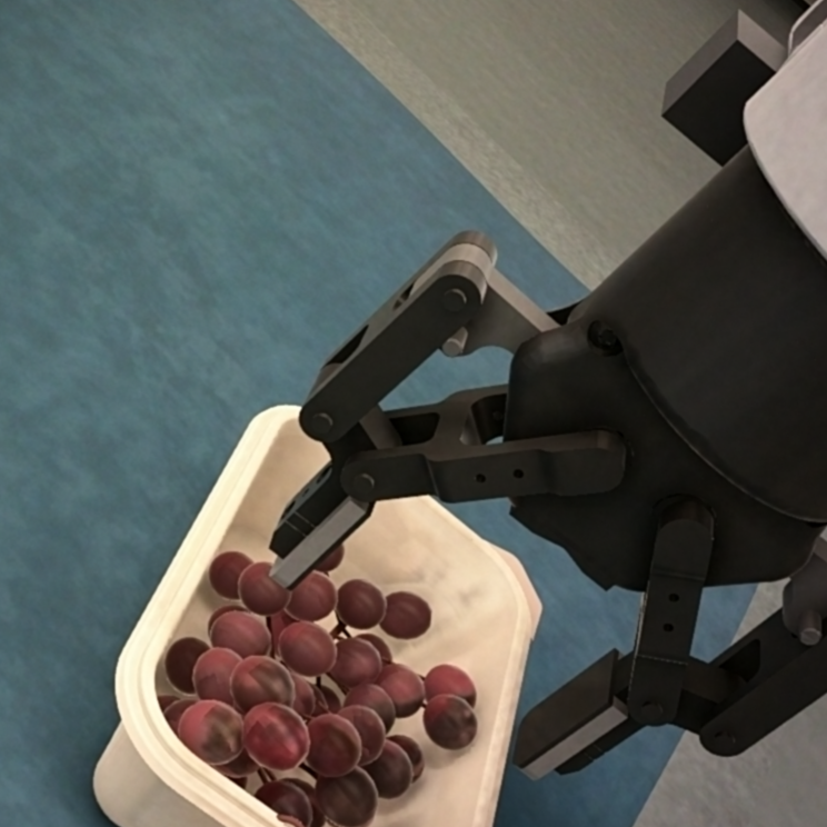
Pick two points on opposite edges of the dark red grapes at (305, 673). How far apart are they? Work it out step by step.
True span ≈ 8.6 cm
Edge pixels: (220, 608), (424, 765)
Span in pixels = √((424 - 220)² + (765 - 608)²) = 257 px
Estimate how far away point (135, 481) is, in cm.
55.7
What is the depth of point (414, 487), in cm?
36.3
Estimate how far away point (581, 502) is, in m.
0.353
